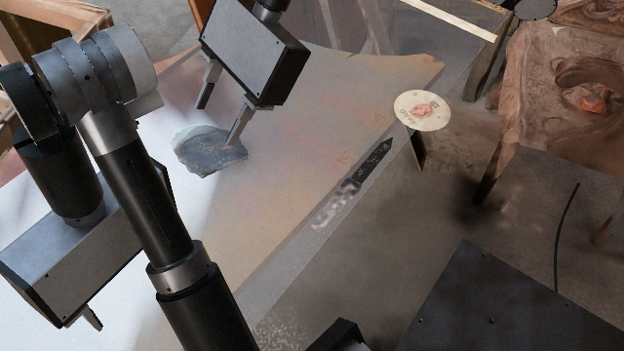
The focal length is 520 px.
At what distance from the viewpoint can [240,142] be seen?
77.9 centimetres

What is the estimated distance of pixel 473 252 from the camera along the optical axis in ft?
4.083

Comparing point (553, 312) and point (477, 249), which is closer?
point (553, 312)

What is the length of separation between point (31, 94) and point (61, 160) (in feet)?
0.197

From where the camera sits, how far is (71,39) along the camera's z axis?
13.37 inches

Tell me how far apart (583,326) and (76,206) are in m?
1.125

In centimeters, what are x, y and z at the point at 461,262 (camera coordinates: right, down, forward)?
(35.4, 20.7, 122.5)

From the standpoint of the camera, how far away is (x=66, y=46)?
13.10 inches

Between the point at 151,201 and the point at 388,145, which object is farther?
the point at 388,145

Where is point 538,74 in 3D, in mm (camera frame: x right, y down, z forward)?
(673, -300, 1537)

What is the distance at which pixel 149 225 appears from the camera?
0.373m

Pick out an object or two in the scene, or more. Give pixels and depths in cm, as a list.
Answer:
- dark pointed knife (352, 183): 74.5 cm
- round cream disc (420, 122): 82.8 cm

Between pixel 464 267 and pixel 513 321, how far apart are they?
0.155m

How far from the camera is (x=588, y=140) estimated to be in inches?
50.57

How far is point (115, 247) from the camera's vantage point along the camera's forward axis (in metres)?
0.472

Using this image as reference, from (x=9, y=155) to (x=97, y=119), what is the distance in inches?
19.70

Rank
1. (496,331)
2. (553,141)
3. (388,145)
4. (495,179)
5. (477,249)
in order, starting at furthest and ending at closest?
(495,179), (553,141), (477,249), (496,331), (388,145)

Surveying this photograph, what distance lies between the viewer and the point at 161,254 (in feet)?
1.249
